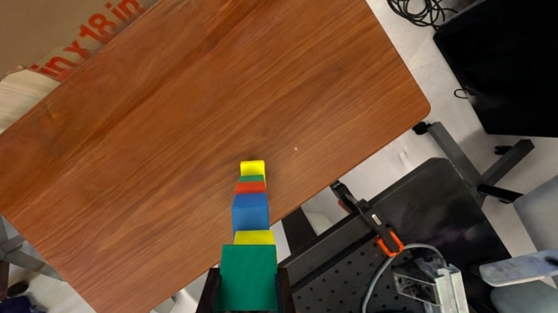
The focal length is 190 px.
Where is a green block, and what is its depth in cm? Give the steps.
Pixel: (247, 276)
Edges: (221, 277), (274, 277)
Apparent span = 274 - 221 = 53 px
Physical span ≈ 2.6 cm
Depth = focal length × physical span / apparent span = 190 × 2.6 / 53 = 9.3 cm
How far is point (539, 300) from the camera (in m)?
0.286
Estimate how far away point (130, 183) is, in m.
0.282
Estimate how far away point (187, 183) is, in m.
0.283
